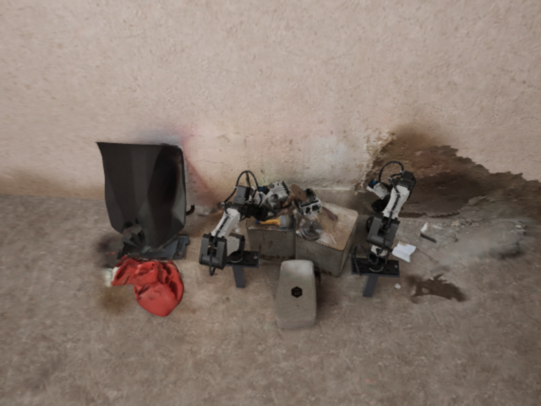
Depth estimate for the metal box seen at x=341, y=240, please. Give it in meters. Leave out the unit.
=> 2.06
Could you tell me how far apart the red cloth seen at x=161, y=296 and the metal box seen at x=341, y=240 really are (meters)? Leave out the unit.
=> 0.90
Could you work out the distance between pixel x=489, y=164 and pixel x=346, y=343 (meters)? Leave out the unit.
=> 1.05
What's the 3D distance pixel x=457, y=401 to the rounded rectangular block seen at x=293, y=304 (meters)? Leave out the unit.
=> 0.79
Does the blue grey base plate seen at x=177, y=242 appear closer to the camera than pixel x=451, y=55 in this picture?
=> no
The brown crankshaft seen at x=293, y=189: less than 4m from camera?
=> yes
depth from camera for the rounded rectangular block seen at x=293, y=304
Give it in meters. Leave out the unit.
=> 2.05
